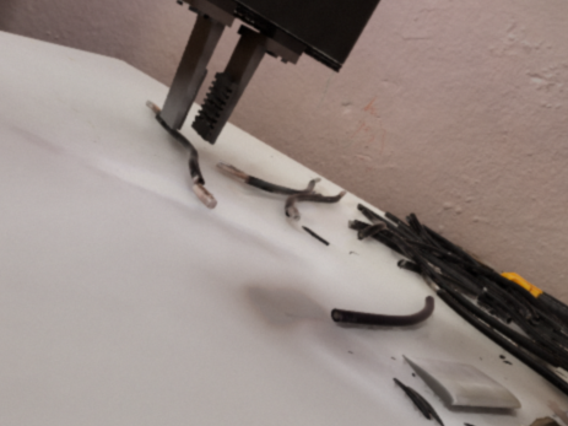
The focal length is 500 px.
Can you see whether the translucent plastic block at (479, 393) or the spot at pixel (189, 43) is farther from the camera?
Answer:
The spot at pixel (189, 43).
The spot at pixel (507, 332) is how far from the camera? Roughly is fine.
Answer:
28 centimeters.
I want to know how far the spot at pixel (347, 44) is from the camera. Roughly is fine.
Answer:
30 centimeters.
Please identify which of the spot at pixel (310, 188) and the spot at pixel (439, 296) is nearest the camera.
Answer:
The spot at pixel (439, 296).
